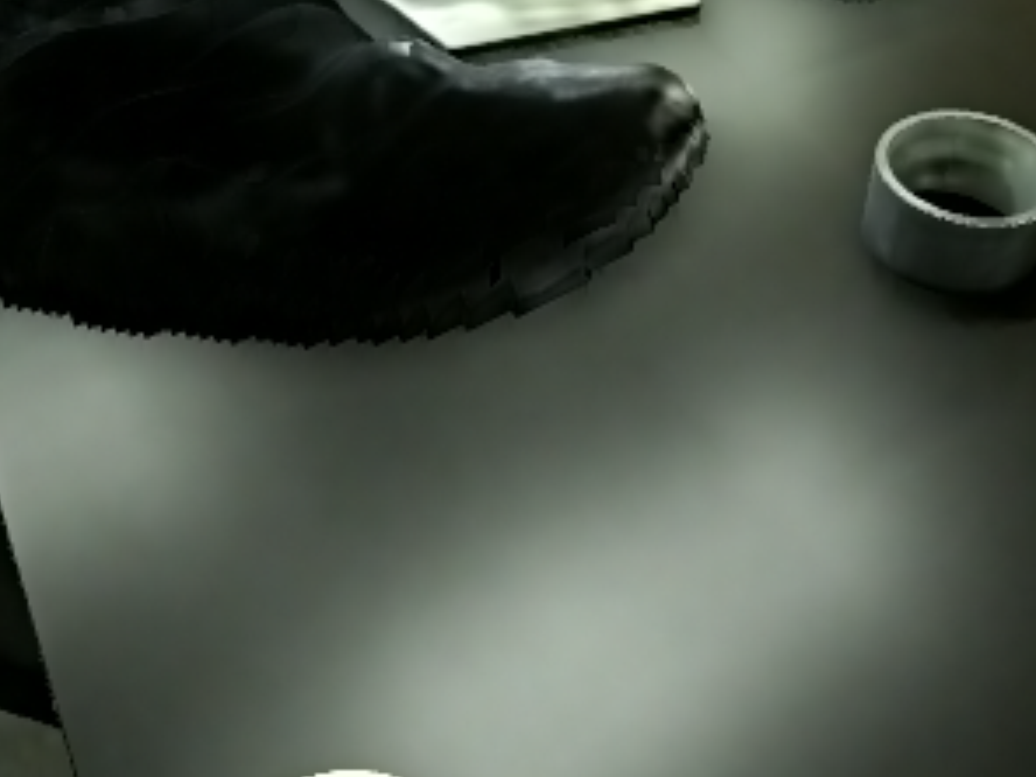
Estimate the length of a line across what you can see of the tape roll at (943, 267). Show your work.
Real size ≈ 9.7 cm
Edges: (931, 289), (989, 116)
Apparent size = √((989 - 931)² + (289 - 116)²) = 182 px
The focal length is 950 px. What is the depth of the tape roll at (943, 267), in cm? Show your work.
Depth = focal length × real size / apparent size = 950 × 9.7 / 182 = 50.6 cm
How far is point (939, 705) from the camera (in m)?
0.35
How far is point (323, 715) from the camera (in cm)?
36.8
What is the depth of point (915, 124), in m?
0.50
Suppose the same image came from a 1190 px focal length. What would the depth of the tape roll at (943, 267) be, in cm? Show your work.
Depth = focal length × real size / apparent size = 1190 × 9.7 / 182 = 63.4 cm
